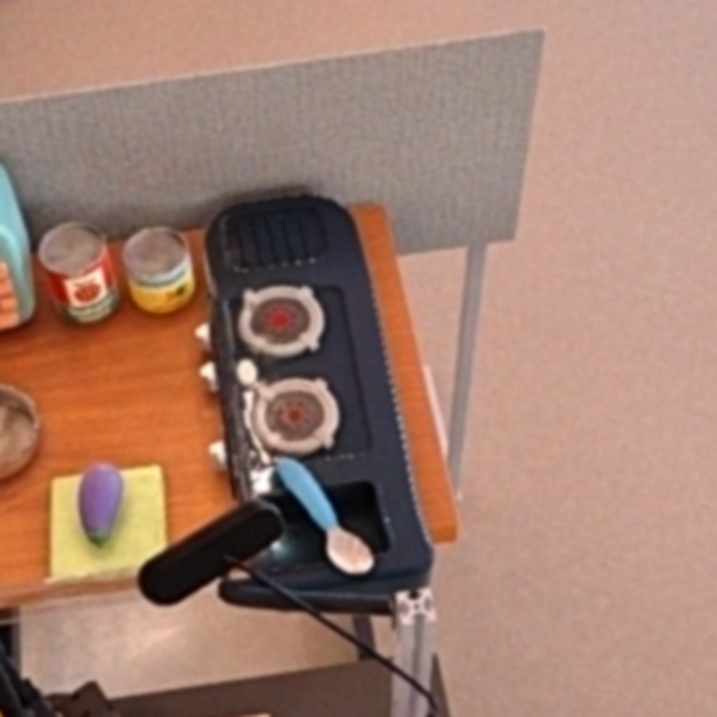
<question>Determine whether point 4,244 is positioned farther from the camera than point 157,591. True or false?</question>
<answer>True.</answer>
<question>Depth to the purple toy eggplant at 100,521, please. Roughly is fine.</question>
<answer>That's 1.1 meters.</answer>
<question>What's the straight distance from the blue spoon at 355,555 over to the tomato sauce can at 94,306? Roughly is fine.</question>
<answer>It's about 0.4 meters.</answer>
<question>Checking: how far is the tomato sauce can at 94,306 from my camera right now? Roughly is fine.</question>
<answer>I'd say 1.3 meters.</answer>
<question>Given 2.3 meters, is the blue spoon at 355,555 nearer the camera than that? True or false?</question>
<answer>True.</answer>
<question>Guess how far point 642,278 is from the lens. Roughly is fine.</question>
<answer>About 2.2 meters from the camera.</answer>
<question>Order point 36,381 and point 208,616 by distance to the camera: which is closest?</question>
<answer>Point 36,381 is closest.</answer>
